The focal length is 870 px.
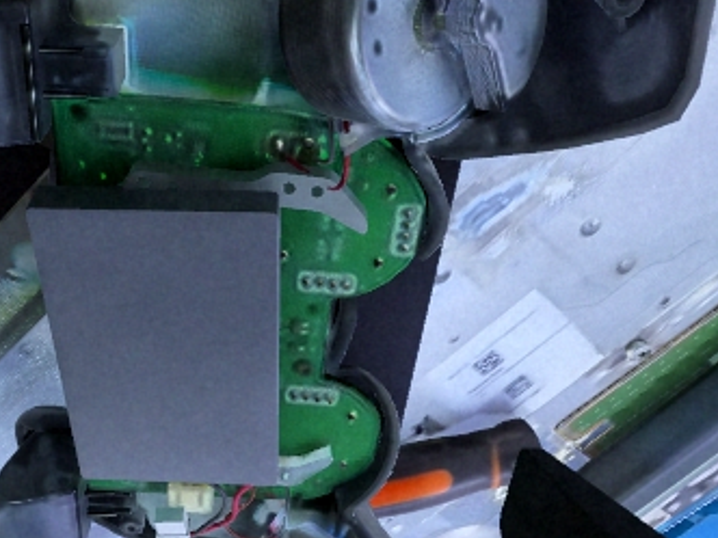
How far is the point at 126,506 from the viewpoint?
0.16 metres

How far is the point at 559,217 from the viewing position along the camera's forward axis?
0.19 meters

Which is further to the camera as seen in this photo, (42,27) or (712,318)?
(712,318)

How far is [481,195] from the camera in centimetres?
17.6

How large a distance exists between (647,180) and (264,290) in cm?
10.0

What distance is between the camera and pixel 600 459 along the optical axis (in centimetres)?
24.4

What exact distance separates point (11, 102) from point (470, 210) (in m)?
0.10

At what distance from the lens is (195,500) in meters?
0.15

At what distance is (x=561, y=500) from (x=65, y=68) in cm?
8.1

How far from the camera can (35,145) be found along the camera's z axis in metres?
0.91

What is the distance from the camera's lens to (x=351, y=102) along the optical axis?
10.0cm

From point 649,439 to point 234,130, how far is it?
163 millimetres

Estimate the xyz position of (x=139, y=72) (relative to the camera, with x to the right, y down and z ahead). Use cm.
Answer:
(-3.1, -2.7, 12.0)

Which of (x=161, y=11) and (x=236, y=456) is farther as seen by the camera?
(x=236, y=456)

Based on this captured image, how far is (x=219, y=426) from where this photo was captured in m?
0.14

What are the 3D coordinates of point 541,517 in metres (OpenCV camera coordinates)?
(0.022, 0.030, 0.107)

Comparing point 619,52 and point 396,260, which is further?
point 396,260
